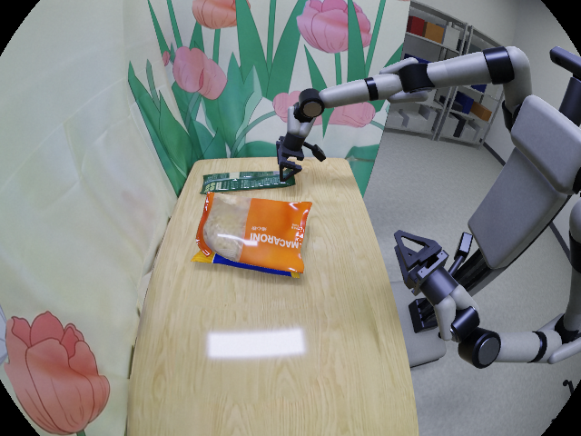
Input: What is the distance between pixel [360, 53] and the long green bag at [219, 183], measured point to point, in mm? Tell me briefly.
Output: They're about 620 millimetres apart.
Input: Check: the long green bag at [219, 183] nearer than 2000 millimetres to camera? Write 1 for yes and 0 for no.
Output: 1
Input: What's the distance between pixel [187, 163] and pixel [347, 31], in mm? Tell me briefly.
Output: Close to 731 millimetres.
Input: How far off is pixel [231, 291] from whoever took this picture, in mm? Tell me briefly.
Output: It's roughly 487 millimetres from the lens.
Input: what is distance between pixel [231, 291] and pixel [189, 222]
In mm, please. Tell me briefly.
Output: Roughly 257 millimetres.
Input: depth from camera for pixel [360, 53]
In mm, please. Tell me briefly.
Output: I'd say 562 millimetres.
